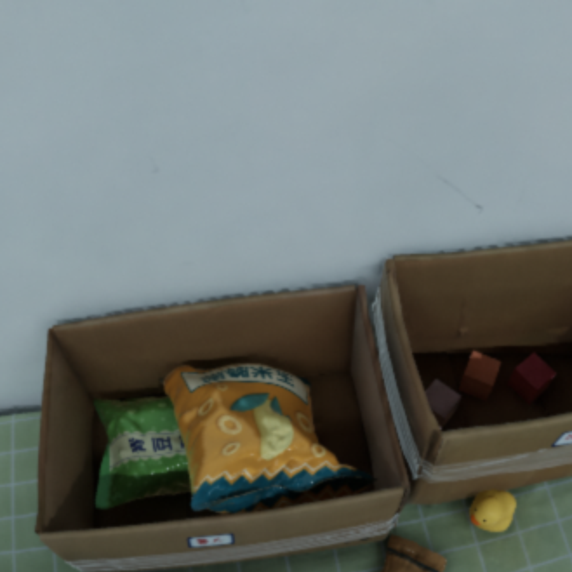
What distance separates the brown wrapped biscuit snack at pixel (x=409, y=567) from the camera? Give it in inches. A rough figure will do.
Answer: 22 in
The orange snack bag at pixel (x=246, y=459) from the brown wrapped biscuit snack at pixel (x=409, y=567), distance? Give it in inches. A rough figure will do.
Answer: 8 in
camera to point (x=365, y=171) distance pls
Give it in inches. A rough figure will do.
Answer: 20 in
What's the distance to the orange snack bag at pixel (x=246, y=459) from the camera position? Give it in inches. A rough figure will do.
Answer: 18 in
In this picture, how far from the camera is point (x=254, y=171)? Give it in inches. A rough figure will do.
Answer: 19 in
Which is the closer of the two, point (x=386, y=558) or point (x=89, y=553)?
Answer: point (x=89, y=553)
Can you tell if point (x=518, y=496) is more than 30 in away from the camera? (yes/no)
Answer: no
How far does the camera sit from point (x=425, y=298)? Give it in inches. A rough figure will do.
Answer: 25 in
